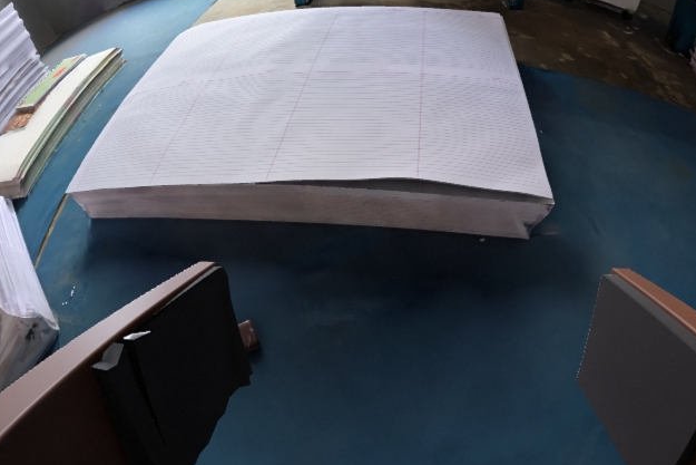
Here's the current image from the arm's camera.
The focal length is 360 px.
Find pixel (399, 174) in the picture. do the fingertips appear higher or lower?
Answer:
lower
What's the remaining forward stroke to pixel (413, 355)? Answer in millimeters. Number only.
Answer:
337
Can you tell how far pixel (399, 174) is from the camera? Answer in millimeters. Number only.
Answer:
457
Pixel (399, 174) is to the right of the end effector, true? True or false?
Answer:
false
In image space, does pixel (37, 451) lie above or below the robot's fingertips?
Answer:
below
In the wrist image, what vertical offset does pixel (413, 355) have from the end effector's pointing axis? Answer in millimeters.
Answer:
down: 221
